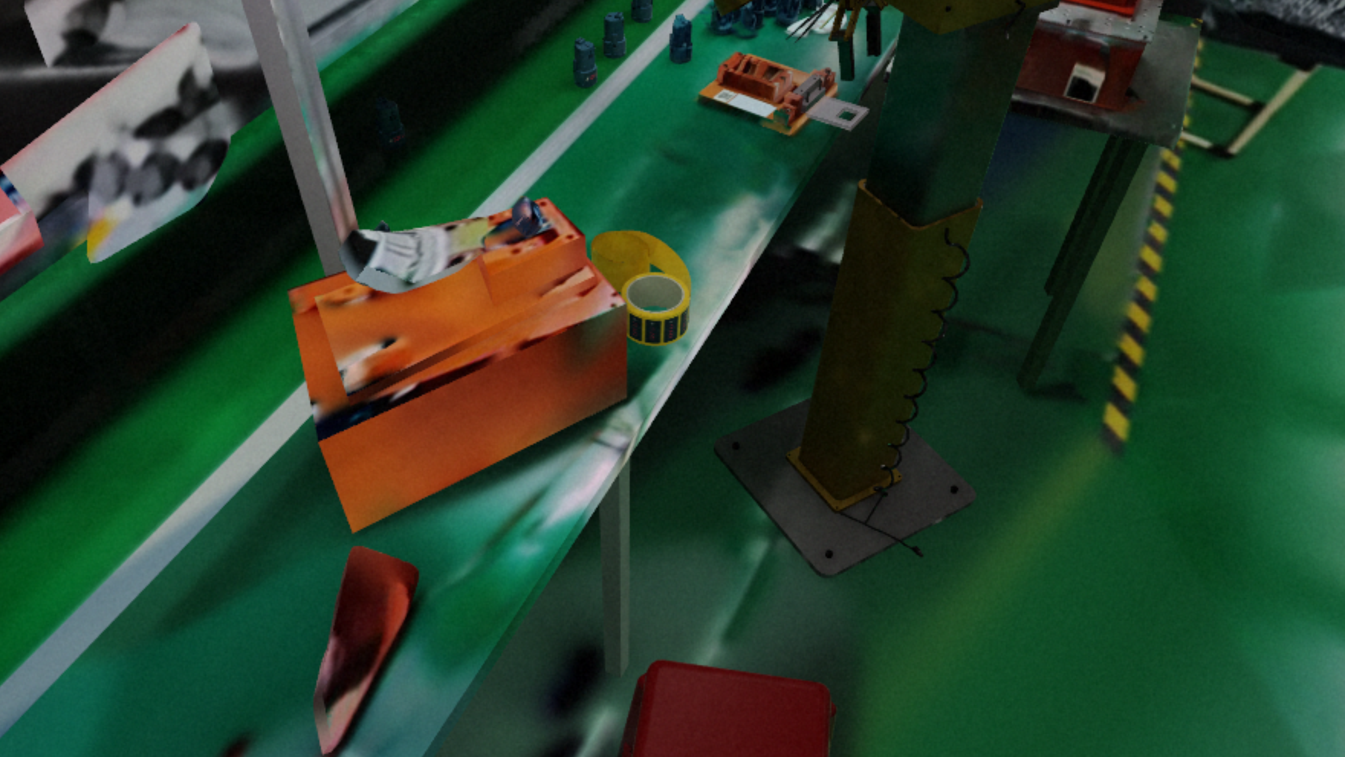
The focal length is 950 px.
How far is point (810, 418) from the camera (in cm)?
206.4
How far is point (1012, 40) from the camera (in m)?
1.361
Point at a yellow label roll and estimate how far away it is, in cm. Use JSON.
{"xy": [625, 246], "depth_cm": 145.2}
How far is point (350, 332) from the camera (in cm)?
108.3
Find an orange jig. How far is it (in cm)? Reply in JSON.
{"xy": [777, 83], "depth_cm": 173.4}
